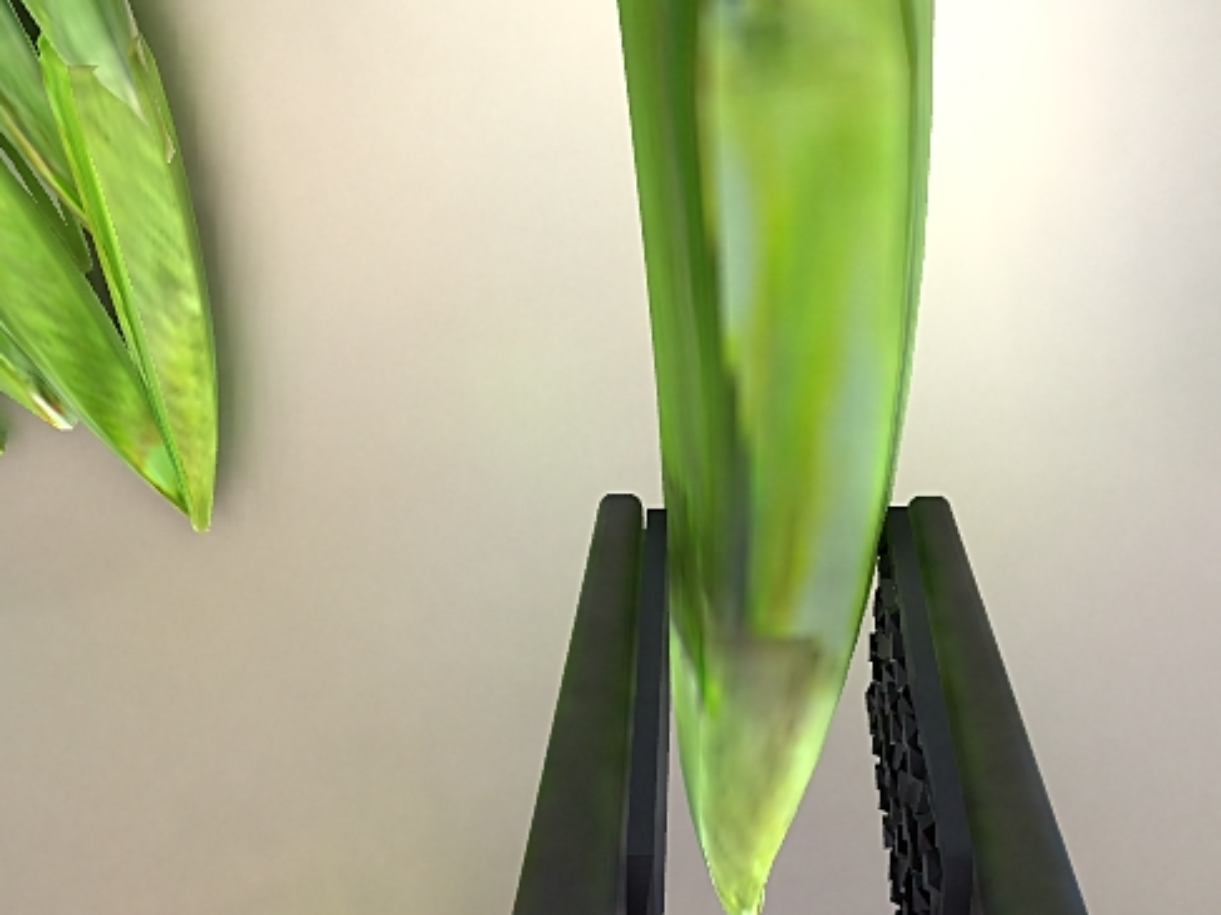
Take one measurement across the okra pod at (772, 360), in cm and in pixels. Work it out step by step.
Real size ≈ 2.3 cm
Opposite edges: (654, 360), (912, 360)
Size in pixels = 912 - 654 = 258 px
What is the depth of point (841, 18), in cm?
11.7
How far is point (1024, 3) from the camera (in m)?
0.31
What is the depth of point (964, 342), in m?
0.37
